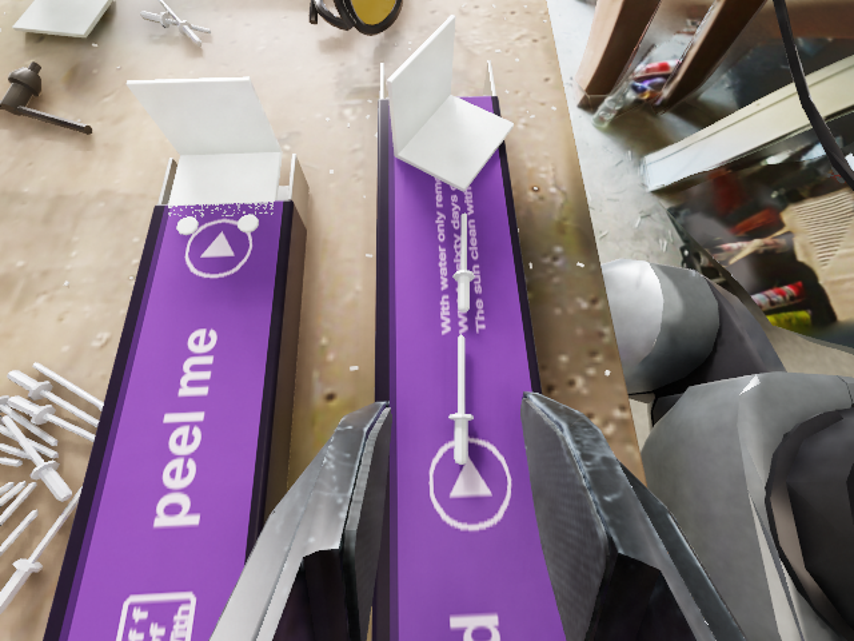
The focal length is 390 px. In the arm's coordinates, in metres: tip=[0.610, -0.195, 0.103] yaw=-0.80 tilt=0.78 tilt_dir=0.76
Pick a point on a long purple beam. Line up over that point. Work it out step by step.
Long purple beam: pixel (207, 367)
Going straight down, the gripper lands at: (450, 416)
Error right in the image: about -0.080 m
Error up in the image: about 0.014 m
Image right, in the arm's axes = (cos(yaw), sin(yaw)) = (cos(-0.80), sin(-0.80)) = (0.697, -0.717)
Image up, in the arm's axes = (-sin(yaw), cos(yaw)) = (0.717, 0.697)
Move = error right * image right + error up * image up = -0.080 * (0.697, -0.717) + 0.014 * (0.717, 0.697) = (-0.046, 0.067) m
New position = tip + move = (0.610, -0.195) + (-0.046, 0.067) = (0.564, -0.128) m
Distance to move = sqrt((-0.046)^2 + 0.067^2) = 0.081 m
Already lined up (within 0.02 m)? 0.081 >= 0.02, so no
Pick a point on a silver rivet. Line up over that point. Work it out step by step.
Silver rivet: pixel (458, 275)
Going straight down, the gripper lands at: (450, 416)
Error right in the image: about 0.002 m
Error up in the image: about 0.048 m
Image right, in the arm's axes = (cos(yaw), sin(yaw)) = (cos(-0.80), sin(-0.80)) = (0.697, -0.717)
Image up, in the arm's axes = (-sin(yaw), cos(yaw)) = (0.717, 0.697)
Move = error right * image right + error up * image up = 0.002 * (0.697, -0.717) + 0.048 * (0.717, 0.697) = (0.036, 0.032) m
New position = tip + move = (0.610, -0.195) + (0.036, 0.032) = (0.646, -0.163) m
Distance to move = sqrt(0.036^2 + 0.032^2) = 0.048 m
Already lined up (within 0.02 m)? 0.048 >= 0.02, so no
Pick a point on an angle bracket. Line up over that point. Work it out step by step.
Angle bracket: pixel (446, 142)
Going straight down, the gripper lands at: (450, 416)
Error right in the image: about -0.002 m
Error up in the image: about 0.112 m
Image right, in the arm's axes = (cos(yaw), sin(yaw)) = (cos(-0.80), sin(-0.80)) = (0.697, -0.717)
Image up, in the arm's axes = (-sin(yaw), cos(yaw)) = (0.717, 0.697)
Move = error right * image right + error up * image up = -0.002 * (0.697, -0.717) + 0.112 * (0.717, 0.697) = (0.079, 0.079) m
New position = tip + move = (0.610, -0.195) + (0.079, 0.079) = (0.689, -0.116) m
Distance to move = sqrt(0.079^2 + 0.079^2) = 0.112 m
Already lined up (within 0.02 m)? 0.112 >= 0.02, so no
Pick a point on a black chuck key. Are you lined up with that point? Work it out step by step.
Black chuck key: pixel (30, 83)
Going straight down, the gripper lands at: (450, 416)
Error right in the image: about -0.213 m
Error up in the image: about 0.162 m
Image right, in the arm's axes = (cos(yaw), sin(yaw)) = (cos(-0.80), sin(-0.80)) = (0.697, -0.717)
Image up, in the arm's axes = (-sin(yaw), cos(yaw)) = (0.717, 0.697)
Move = error right * image right + error up * image up = -0.213 * (0.697, -0.717) + 0.162 * (0.717, 0.697) = (-0.032, 0.266) m
New position = tip + move = (0.610, -0.195) + (-0.032, 0.266) = (0.578, 0.071) m
Distance to move = sqrt((-0.032)^2 + 0.266^2) = 0.268 m
Lined up (within 0.02 m)? 0.268 >= 0.02, so no
